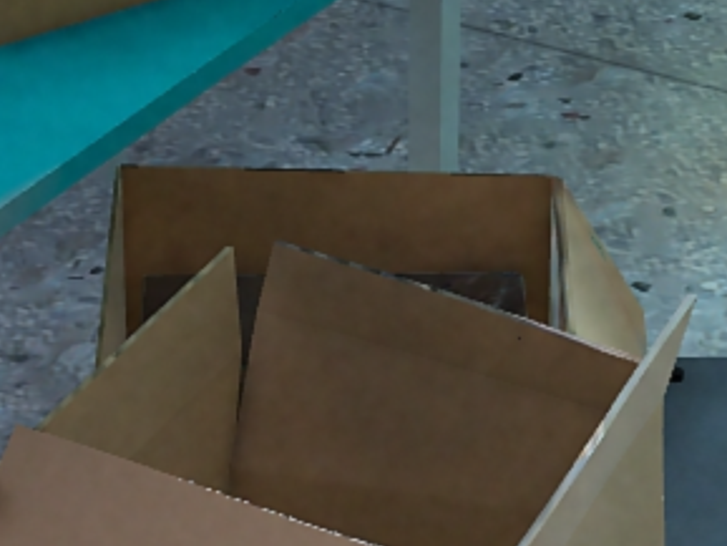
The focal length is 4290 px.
Operator: What's the camera's distance to the brown cardboard located at x=31, y=18 (m)? Reply in plain English.
Robot: Around 3.59m.
Operator: the depth at the surface at x=298, y=333 (m)? Reply in plain English.
Robot: About 3.79m from the camera.
Operator: Tell me the distance from the viewpoint to the surface at x=192, y=348. Use m. Reply in plain English.
Robot: 3.71m, roughly.
Operator: Measure how far the brown cardboard located at x=31, y=18 and the surface at x=451, y=348 are from each other. Use m. Reply in plain English.
Robot: They're about 0.47m apart.
Operator: What's the range from the camera to the surface at x=194, y=383 (m)? Reply in plain English.
Robot: That's 3.72m.
Operator: How much is the distance from the surface at x=298, y=333 to the surface at x=194, y=383 (m)? Reply in plain English.
Robot: It comes to 0.12m.
